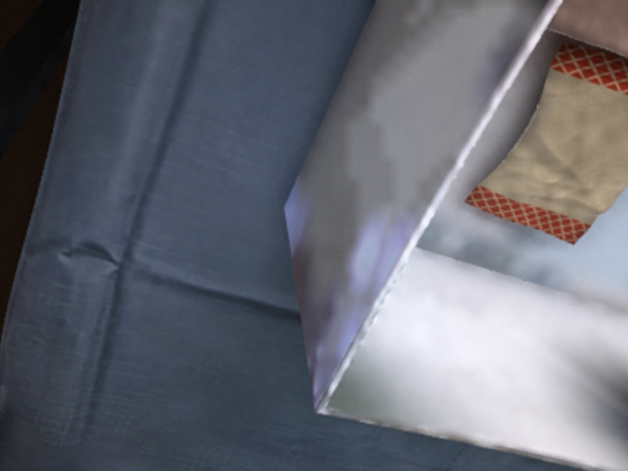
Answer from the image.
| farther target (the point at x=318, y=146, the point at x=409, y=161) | The point at x=318, y=146. |
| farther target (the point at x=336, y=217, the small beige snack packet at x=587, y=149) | The small beige snack packet at x=587, y=149. |
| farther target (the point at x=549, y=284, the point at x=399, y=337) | The point at x=549, y=284. |
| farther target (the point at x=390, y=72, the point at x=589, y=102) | The point at x=589, y=102. |
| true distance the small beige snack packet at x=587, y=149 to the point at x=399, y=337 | 0.102 meters. |
